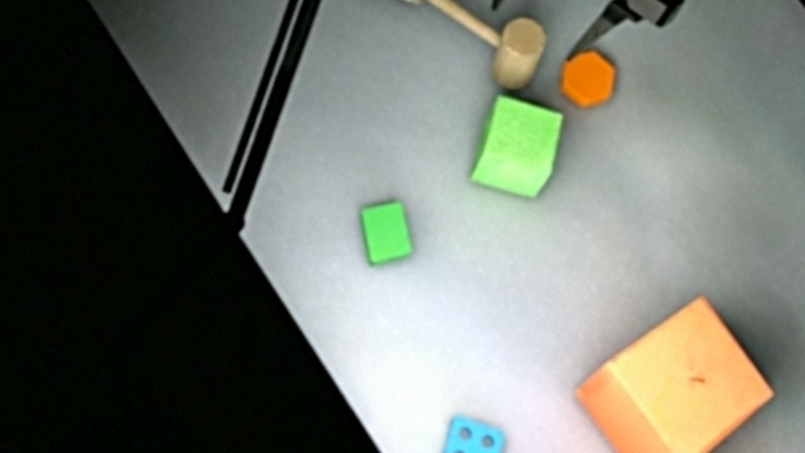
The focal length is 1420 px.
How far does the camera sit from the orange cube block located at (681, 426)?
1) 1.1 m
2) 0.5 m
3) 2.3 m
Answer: 1
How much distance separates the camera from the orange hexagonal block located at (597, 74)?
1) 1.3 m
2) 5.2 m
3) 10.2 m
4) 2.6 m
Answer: 1
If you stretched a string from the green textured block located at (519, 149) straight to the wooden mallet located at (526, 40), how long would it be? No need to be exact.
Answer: 0.1 m
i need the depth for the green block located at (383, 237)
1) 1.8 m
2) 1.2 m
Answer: 2
